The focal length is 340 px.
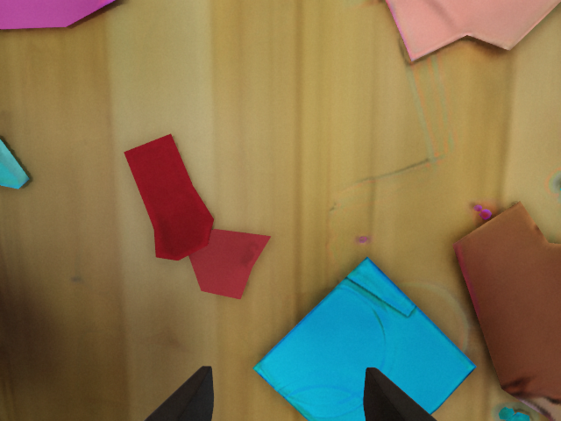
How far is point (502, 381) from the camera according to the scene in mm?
190

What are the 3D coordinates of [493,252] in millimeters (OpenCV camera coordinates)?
(115, 22, 182)

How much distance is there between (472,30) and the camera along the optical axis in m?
0.171

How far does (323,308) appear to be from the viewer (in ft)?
0.618

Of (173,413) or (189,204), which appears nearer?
(173,413)

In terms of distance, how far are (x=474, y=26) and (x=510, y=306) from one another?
15.0cm

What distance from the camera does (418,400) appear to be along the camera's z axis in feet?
0.641

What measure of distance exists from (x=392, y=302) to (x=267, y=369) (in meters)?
0.080

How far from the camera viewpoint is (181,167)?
7.17 inches

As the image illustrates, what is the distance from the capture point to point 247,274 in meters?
0.188

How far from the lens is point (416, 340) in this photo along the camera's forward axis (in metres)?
0.192

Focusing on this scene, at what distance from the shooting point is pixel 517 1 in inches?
6.63

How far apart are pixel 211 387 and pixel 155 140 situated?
129 millimetres

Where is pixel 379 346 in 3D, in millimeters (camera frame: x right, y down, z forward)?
(57, 78, 192)

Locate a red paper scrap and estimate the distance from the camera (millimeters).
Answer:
(223, 253), 187 millimeters

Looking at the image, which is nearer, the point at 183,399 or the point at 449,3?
the point at 183,399

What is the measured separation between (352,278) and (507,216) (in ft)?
0.291

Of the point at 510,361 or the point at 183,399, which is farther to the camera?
the point at 510,361
